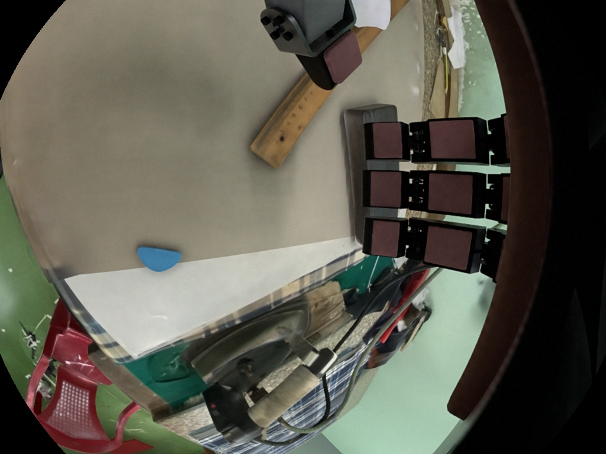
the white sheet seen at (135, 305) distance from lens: 6.6 in
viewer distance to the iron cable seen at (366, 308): 15.5 in
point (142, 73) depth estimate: 4.2 in
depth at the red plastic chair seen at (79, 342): 19.4 in
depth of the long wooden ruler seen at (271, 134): 7.3 in
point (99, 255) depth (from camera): 5.2 in
